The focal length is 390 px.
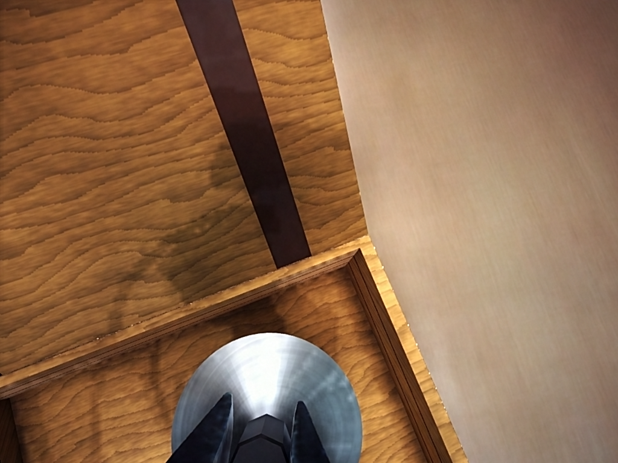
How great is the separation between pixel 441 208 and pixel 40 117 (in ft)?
0.68

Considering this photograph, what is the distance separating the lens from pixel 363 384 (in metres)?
0.21

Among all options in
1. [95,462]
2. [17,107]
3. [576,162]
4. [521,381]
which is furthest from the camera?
[576,162]

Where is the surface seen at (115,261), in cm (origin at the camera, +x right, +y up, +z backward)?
(-7.2, -1.1, -14.6)

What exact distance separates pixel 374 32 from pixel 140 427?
282 millimetres

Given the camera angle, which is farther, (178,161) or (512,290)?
(512,290)

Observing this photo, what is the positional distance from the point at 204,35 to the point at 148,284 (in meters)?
0.09

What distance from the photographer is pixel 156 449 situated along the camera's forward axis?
0.655 feet

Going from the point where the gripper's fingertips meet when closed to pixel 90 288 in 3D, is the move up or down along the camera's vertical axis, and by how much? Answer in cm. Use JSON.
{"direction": "up", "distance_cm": 2.8}

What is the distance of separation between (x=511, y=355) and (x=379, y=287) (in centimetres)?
11.2

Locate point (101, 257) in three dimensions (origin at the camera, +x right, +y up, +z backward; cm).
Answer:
(-7.6, -1.0, -14.4)

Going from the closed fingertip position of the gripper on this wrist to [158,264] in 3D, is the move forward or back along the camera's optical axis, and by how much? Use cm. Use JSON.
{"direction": "forward", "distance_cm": 4.8}

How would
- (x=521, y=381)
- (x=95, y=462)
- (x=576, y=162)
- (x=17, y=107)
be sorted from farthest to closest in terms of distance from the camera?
(x=576, y=162)
(x=521, y=381)
(x=95, y=462)
(x=17, y=107)

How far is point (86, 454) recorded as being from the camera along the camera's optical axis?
19.8 cm

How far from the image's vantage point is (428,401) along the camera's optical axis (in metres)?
0.16

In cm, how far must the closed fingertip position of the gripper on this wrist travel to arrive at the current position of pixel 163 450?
13.2

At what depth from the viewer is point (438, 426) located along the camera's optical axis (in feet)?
0.51

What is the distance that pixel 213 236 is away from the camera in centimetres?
15.2

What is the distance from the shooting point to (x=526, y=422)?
0.21 meters

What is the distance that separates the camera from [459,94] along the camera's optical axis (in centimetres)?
26.1

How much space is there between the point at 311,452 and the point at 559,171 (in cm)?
24.6

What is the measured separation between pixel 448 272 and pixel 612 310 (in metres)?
0.10

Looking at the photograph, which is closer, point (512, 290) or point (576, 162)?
point (512, 290)

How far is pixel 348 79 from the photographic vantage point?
261 millimetres

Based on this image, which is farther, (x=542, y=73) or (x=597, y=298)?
(x=542, y=73)

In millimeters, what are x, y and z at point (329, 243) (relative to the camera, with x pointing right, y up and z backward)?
(9, -5, -169)

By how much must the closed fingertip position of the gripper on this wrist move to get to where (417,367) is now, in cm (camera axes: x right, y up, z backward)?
(5.5, -0.6, -5.7)
